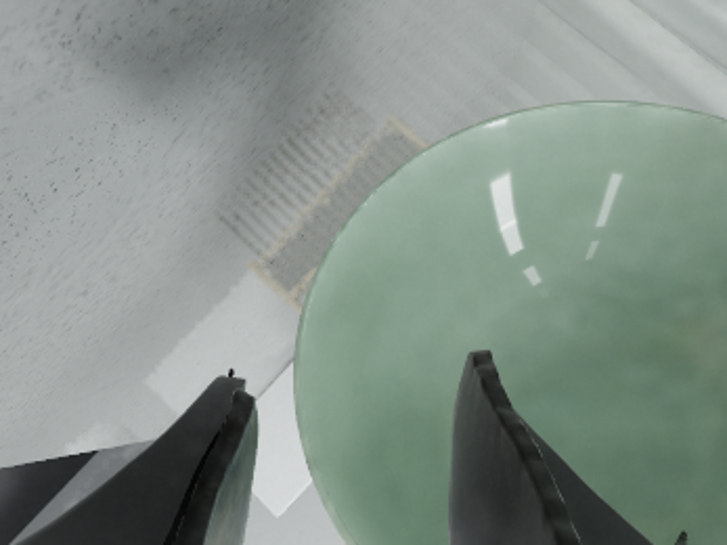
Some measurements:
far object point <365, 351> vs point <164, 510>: point <365, 351>
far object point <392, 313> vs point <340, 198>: point <340, 198>
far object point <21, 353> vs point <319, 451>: point <21, 353>
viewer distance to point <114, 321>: 20.8 in
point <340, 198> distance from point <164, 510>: 28.1 in
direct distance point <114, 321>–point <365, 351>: 10.7 in
